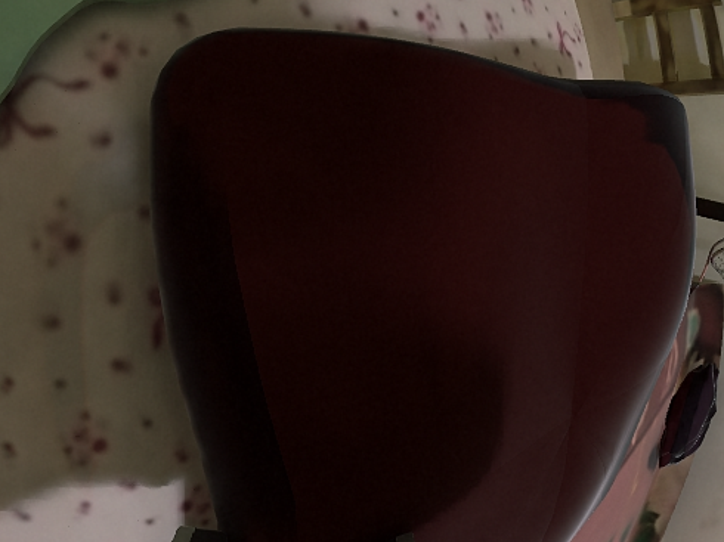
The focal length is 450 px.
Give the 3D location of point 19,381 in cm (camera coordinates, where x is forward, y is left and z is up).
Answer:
(9.6, 9.5, -3.3)

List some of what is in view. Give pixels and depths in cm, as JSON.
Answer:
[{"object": "dark crumpled clothes", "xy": [702, 402], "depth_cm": 91.9}, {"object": "folded maroon shirt", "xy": [460, 334], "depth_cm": 10.3}]

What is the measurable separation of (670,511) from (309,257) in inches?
72.31

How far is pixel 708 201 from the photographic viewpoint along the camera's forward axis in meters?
0.823

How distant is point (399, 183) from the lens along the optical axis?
0.093 m

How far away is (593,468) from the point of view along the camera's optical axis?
0.171 meters

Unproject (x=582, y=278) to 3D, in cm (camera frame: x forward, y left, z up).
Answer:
(14.9, -8.1, -0.3)

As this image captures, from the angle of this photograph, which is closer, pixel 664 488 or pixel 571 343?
pixel 571 343

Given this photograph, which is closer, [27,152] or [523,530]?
[27,152]

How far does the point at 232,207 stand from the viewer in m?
0.077

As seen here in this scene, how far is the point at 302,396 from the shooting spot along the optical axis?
0.276 feet

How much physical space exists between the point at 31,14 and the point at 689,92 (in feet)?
4.518

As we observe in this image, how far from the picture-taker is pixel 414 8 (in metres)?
0.163

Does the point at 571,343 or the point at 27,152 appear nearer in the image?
the point at 27,152

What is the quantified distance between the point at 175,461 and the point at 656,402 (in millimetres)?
1079

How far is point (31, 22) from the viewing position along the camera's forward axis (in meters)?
0.078

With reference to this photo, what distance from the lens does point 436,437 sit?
102 millimetres

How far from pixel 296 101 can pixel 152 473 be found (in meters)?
0.122
